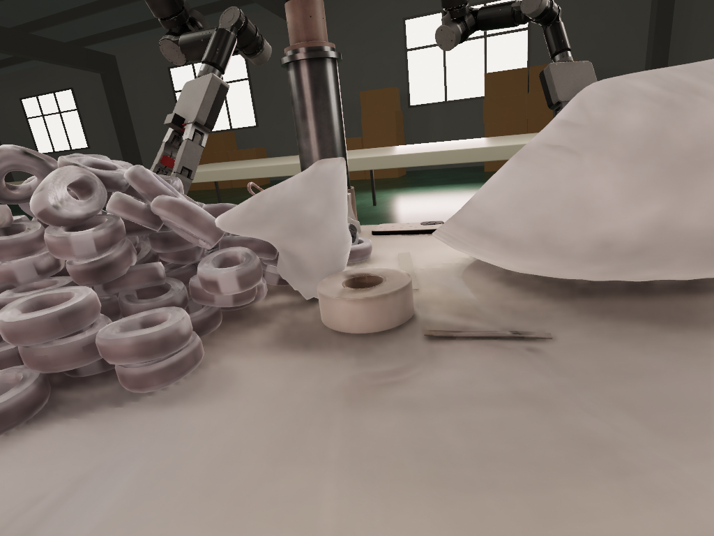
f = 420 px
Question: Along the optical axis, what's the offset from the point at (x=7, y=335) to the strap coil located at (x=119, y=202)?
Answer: 3.9 inches.

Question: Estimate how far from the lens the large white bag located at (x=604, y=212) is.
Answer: 16.5 inches.

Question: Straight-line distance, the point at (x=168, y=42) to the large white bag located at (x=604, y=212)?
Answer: 42.1 inches.

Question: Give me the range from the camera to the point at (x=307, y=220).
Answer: 20.4 inches.

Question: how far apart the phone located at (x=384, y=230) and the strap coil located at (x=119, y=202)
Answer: 21.8 inches.

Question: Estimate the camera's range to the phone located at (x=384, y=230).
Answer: 36.8 inches.

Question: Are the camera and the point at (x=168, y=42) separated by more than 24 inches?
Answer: Yes.

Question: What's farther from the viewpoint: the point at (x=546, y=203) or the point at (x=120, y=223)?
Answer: The point at (x=120, y=223).

